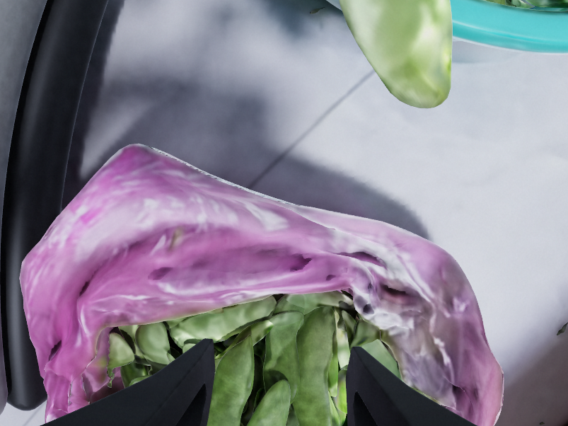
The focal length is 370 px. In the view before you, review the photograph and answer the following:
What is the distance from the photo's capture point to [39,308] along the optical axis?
228 millimetres

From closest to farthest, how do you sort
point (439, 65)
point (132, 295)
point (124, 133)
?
point (439, 65), point (132, 295), point (124, 133)

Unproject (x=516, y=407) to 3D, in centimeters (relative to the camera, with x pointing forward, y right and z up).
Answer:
(33.7, 27.7, -22.5)

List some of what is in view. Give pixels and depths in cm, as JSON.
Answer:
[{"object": "green pod", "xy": [320, 355], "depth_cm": 26.7}]

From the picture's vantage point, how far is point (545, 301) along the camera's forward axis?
32.5 centimetres

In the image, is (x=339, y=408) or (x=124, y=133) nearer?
(x=339, y=408)

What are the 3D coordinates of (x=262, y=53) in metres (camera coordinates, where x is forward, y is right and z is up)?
(0.339, -0.020, 0.155)

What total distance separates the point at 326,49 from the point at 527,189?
24.2cm

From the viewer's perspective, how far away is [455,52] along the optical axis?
0.318m

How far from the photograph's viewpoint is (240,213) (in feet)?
0.898

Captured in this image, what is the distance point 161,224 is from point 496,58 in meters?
0.356

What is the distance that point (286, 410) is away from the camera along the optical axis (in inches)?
9.84

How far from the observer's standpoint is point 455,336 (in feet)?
0.843

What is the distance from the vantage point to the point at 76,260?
0.832 ft

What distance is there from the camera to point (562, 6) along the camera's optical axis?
0.611ft

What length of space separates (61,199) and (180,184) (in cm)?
15.3

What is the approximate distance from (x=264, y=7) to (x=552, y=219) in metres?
0.365

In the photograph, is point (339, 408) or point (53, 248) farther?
point (339, 408)
